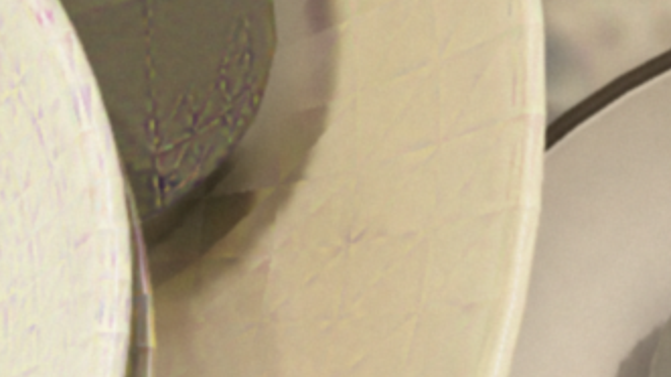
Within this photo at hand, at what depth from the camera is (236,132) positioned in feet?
0.772

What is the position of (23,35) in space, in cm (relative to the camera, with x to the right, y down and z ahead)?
(-2.7, -1.3, 17.1)

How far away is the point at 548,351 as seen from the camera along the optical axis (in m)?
0.259

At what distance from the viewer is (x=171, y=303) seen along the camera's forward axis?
0.796 feet

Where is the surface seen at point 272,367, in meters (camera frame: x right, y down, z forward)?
(-0.007, 0.020, 0.228)

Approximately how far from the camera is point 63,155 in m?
0.171

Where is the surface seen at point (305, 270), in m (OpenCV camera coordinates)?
(-0.003, 0.009, 0.231)

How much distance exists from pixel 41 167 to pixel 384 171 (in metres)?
0.058

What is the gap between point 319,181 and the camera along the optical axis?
23.3 centimetres

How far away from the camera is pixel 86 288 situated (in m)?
0.167

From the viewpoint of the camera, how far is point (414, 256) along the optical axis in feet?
0.713

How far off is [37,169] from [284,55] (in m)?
0.068

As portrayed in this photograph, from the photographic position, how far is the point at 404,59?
8.90 inches

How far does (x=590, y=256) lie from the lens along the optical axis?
0.854ft

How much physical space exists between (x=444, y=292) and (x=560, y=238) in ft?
0.157
